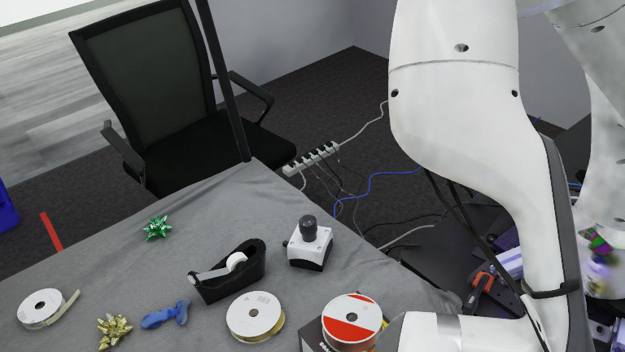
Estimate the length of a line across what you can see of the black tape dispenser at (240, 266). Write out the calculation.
True size ≈ 14.5 cm
Edges: (196, 291), (266, 253)
Apparent size = √((266 - 196)² + (291 - 253)²) = 80 px
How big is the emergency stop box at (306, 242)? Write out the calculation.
True size ≈ 8.8 cm
Edges: (291, 236), (330, 252)
Apparent size = √((330 - 291)² + (252 - 236)²) = 42 px
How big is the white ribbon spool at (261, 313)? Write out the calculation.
True size ≈ 9.9 cm
Edges: (229, 328), (280, 305)
Apparent size = √((280 - 229)² + (328 - 305)²) = 56 px
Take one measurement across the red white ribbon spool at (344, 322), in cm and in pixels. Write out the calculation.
True size ≈ 9.4 cm
Edges: (322, 322), (381, 322)
Apparent size = 381 - 322 = 59 px
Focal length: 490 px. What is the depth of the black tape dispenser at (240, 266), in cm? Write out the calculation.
Distance from the camera = focal length · true size / apparent size = 490 · 14.5 / 80 = 88.8 cm
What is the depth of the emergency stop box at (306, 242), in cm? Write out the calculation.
Distance from the camera = focal length · true size / apparent size = 490 · 8.8 / 42 = 102.7 cm
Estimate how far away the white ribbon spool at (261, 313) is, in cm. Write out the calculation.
Distance from the camera = focal length · true size / apparent size = 490 · 9.9 / 56 = 86.6 cm
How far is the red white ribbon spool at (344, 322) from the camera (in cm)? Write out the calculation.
Distance from the camera = focal length · true size / apparent size = 490 · 9.4 / 59 = 78.1 cm
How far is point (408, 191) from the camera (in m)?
2.246
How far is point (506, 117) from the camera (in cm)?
38.3
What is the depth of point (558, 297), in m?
0.386
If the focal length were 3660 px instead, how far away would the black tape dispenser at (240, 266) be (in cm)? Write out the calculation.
Distance from the camera = focal length · true size / apparent size = 3660 · 14.5 / 80 = 663.4 cm
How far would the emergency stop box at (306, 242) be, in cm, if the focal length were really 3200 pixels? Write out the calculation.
Distance from the camera = focal length · true size / apparent size = 3200 · 8.8 / 42 = 670.5 cm
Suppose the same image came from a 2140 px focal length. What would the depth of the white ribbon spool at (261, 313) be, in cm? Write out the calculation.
Distance from the camera = focal length · true size / apparent size = 2140 · 9.9 / 56 = 378.3 cm
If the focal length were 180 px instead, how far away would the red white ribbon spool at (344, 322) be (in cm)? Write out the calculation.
Distance from the camera = focal length · true size / apparent size = 180 · 9.4 / 59 = 28.7 cm
